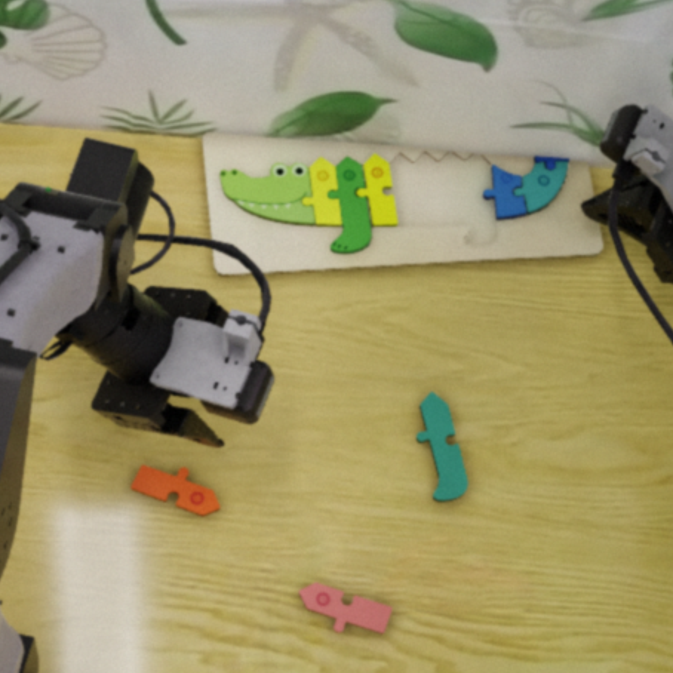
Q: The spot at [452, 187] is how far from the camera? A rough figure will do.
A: 129 centimetres
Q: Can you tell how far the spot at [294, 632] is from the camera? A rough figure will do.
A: 114 centimetres
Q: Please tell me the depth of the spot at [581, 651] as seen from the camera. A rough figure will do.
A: 115 centimetres
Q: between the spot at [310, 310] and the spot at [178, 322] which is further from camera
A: the spot at [310, 310]
